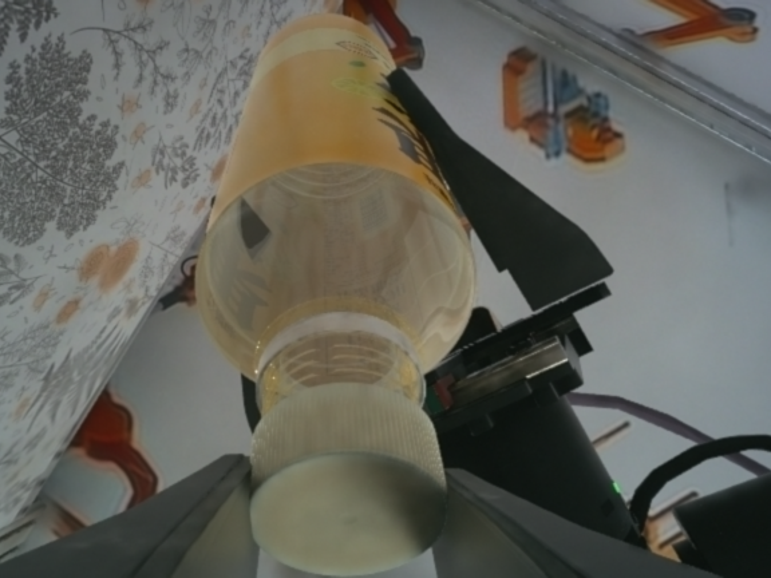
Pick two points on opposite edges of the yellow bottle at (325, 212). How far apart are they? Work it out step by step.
Physical span ~ 5.1 cm
Edge pixels: (209, 221), (453, 204)
Span in pixels = sqrt((453 - 209)**2 + (221 - 204)**2) = 245 px
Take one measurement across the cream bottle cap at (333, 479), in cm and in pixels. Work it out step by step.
Physical span ~ 2.7 cm
Edge pixels: (251, 479), (445, 479)
Span in pixels = 445 - 251 = 194 px
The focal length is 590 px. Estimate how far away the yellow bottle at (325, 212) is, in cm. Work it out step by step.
Distance = focal length * physical span / span in pixels = 590 * 5.1 / 245 = 12.3 cm
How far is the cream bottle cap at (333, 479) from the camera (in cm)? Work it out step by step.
Distance = focal length * physical span / span in pixels = 590 * 2.7 / 194 = 8.2 cm
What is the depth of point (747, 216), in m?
0.668
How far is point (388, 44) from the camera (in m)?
0.689
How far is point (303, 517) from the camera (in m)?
0.087
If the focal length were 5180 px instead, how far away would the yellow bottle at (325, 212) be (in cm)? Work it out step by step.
Distance = focal length * physical span / span in pixels = 5180 * 5.1 / 245 = 107.8 cm
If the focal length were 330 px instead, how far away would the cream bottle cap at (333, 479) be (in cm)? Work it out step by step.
Distance = focal length * physical span / span in pixels = 330 * 2.7 / 194 = 4.6 cm
